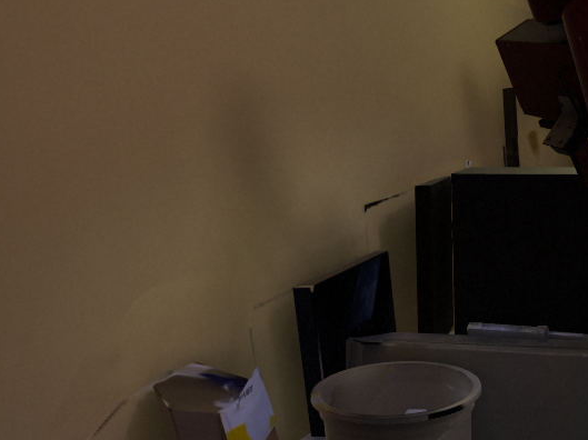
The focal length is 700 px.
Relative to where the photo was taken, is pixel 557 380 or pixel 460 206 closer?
pixel 557 380

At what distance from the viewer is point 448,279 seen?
98.5 centimetres

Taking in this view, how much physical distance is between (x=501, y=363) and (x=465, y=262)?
0.729ft

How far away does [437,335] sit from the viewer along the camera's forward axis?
76.3 centimetres

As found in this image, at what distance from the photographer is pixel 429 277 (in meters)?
0.870

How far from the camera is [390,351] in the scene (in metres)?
0.707

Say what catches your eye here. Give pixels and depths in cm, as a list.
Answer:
- clear screwdriver (481, 332): 70.2 cm

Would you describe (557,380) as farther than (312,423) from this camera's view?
No

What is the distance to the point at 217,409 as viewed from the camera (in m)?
0.560

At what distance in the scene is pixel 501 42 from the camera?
0.624 meters

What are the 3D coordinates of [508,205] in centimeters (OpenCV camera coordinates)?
(25.8, -1.8, 81.0)

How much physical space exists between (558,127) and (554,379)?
0.228m

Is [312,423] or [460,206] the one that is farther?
[460,206]

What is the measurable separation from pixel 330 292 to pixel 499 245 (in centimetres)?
23.1

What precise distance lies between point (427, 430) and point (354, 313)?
246mm

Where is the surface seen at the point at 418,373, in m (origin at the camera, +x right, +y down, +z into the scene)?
(0.122, 0.149, 0.672)

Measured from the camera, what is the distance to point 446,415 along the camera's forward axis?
0.544m

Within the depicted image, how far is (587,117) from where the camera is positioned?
1.884 ft
